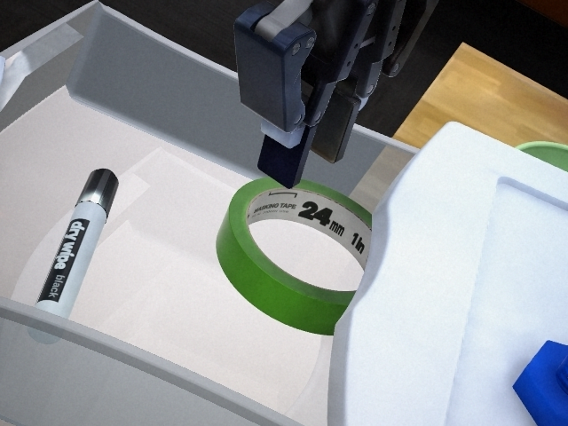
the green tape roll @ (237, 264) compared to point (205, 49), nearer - the green tape roll @ (237, 264)
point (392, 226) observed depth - 62 cm
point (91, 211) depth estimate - 65 cm
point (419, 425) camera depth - 52 cm
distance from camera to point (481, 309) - 60 cm
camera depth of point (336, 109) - 60 cm
